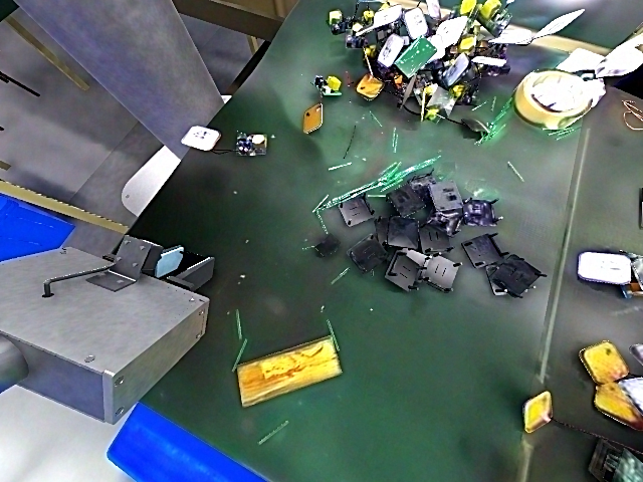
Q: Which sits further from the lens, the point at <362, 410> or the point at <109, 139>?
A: The point at <109, 139>
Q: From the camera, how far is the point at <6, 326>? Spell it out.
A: One hundred twenty-five millimetres
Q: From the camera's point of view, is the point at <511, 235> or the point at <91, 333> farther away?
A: The point at <511, 235>
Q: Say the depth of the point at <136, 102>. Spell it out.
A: Three hundred twenty-five millimetres
